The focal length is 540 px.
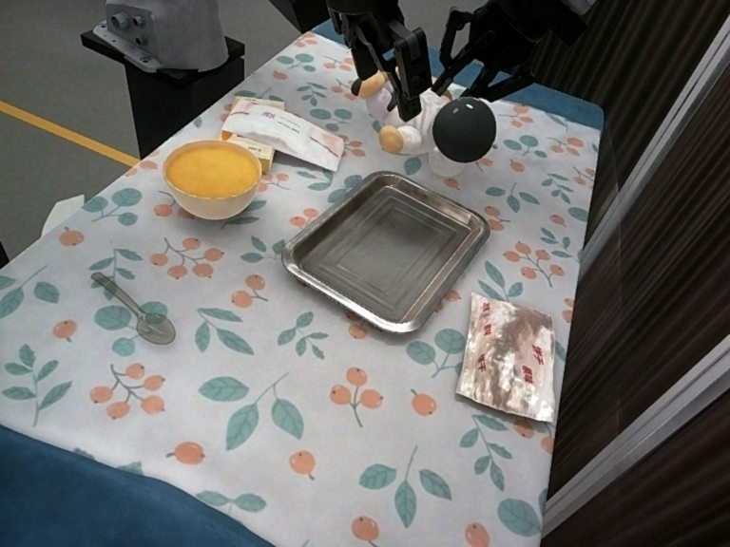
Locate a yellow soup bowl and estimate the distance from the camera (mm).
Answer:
(233,169), 675 mm

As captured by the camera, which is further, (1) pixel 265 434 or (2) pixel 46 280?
(2) pixel 46 280

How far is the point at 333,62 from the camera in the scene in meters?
1.003

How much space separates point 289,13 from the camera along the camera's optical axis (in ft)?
1.315

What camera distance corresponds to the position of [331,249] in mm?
671

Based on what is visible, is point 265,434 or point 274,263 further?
point 274,263

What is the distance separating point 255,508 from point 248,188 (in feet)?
1.197

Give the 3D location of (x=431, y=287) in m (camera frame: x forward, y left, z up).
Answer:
(0.651, -0.079, -0.016)

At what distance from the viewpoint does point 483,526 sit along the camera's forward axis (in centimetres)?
47.4

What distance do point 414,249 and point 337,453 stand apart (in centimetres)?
29.1

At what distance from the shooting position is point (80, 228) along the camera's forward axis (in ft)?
2.062

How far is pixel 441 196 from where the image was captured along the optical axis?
2.480ft

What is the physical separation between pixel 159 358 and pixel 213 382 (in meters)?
0.060

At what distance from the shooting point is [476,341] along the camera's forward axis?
23.59 inches

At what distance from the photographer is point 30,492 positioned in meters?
0.437

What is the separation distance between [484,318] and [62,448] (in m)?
0.434

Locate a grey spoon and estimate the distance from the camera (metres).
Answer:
(159, 330), 0.555 metres

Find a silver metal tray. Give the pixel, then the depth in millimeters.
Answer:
(381,233), 706 millimeters

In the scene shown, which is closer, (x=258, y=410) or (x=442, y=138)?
(x=258, y=410)

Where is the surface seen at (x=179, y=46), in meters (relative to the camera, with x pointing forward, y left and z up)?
(0.850, 0.291, 0.356)
